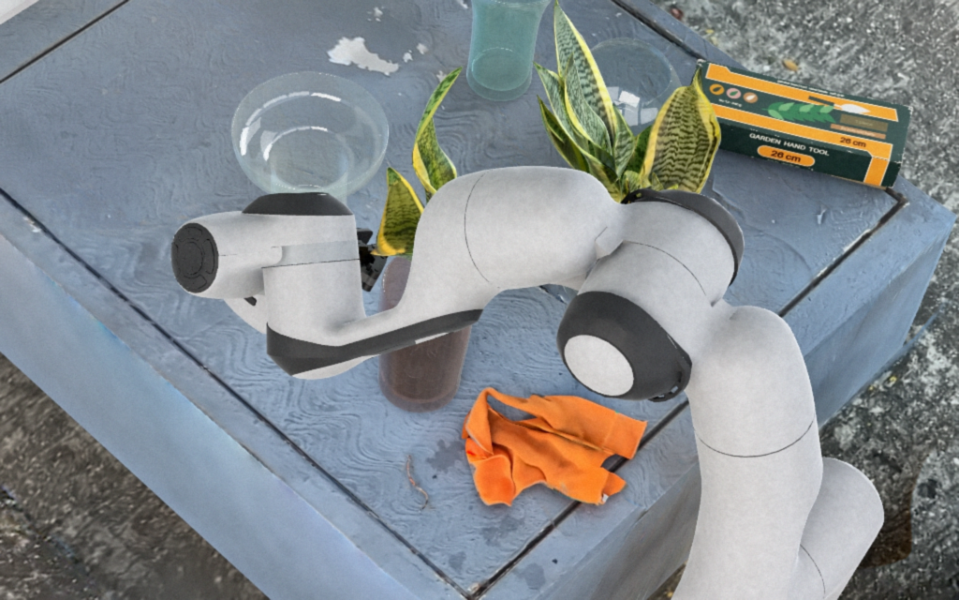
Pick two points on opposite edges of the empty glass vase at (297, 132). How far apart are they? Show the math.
Physical size ≈ 18.9 cm
Edges: (231, 123), (386, 146)
Apparent size = √((386 − 231)² + (146 − 123)²) = 157 px
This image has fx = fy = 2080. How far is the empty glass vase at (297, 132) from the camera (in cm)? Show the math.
Depth = focal length × physical size / apparent size = 2080 × 18.9 / 157 = 250.4 cm
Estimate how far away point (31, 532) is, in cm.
268.1
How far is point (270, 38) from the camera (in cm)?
280.8
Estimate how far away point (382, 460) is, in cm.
242.7
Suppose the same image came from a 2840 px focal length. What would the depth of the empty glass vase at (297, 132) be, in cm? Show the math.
Depth = focal length × physical size / apparent size = 2840 × 18.9 / 157 = 341.9 cm
